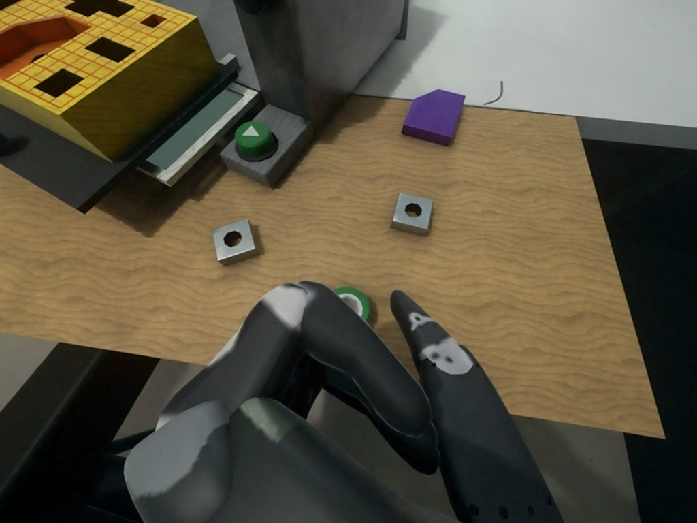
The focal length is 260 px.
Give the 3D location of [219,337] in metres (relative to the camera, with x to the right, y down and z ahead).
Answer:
(-0.087, 0.051, 0.174)

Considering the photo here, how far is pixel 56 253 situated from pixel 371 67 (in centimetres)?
33.8

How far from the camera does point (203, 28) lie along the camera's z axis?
263mm

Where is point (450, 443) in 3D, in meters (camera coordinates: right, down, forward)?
(0.034, 0.061, 0.087)

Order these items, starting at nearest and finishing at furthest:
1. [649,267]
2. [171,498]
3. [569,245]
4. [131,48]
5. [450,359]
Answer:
[171,498] → [450,359] → [131,48] → [569,245] → [649,267]

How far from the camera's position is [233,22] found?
0.877ft

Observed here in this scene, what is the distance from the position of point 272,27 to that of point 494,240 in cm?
21.8

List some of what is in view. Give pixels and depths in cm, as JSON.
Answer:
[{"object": "purple block", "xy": [427, 120], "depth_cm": 23.7}, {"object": "silver metal block", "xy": [407, 223], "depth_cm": 19.5}]

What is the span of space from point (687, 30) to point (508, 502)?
22.16 inches

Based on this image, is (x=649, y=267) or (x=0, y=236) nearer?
(x=0, y=236)

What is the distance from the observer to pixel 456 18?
325 millimetres

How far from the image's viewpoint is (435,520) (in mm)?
44

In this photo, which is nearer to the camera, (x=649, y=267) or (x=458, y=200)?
(x=458, y=200)

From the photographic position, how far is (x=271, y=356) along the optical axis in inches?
2.15

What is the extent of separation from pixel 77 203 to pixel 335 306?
19.9 cm

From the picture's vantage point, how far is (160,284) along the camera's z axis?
18.8cm

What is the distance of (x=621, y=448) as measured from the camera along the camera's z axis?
0.780 metres

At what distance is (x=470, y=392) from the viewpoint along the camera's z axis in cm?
9.9
